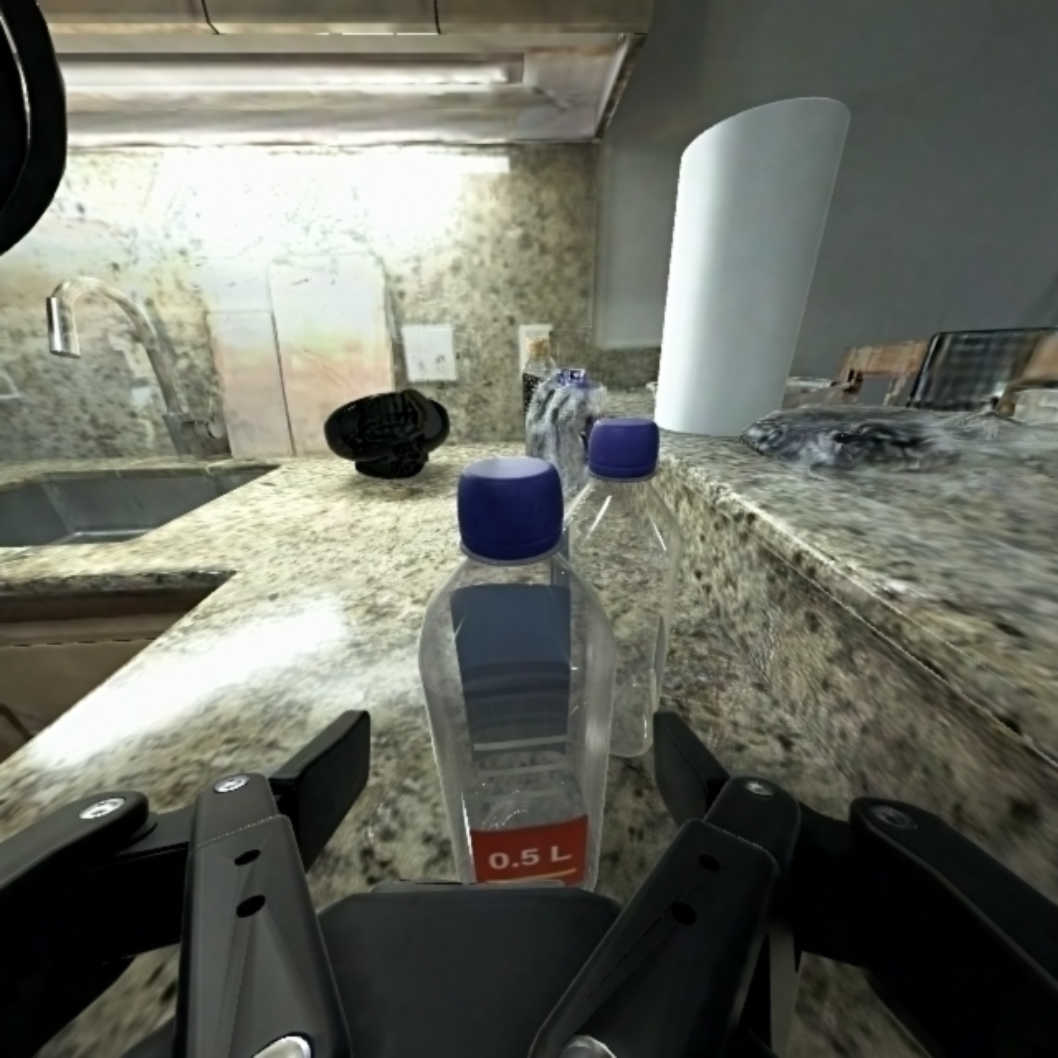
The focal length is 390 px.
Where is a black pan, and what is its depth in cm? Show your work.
Location: (392, 425)
Edges: (327, 446), (449, 427)
Size in the image = √((449 − 327)² + (446 − 427)²) = 123 px
Real size ≈ 20.8 cm
Depth = focal length × real size ÷ size in the image = 390 × 20.8 ÷ 123 = 66.0 cm
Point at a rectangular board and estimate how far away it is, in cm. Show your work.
Location: (257, 356)
Edges: (239, 314), (261, 457)
Size in the image = √((261 − 239)² + (457 − 314)²) = 145 px
Real size ≈ 30.4 cm
Depth = focal length × real size ÷ size in the image = 390 × 30.4 ÷ 145 = 81.8 cm
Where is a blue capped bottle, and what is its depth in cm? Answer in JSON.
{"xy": [498, 686], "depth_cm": 10.1}
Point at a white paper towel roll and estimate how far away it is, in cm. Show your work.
Location: (764, 278)
Edges: (673, 246), (811, 279)
Size in the image = √((811 − 673)² + (279 − 246)²) = 142 px
Real size ≈ 14.5 cm
Depth = focal length × real size ÷ size in the image = 390 × 14.5 ÷ 142 = 39.8 cm
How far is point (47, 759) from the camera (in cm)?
22.6
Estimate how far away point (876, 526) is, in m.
0.219
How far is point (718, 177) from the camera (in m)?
0.367
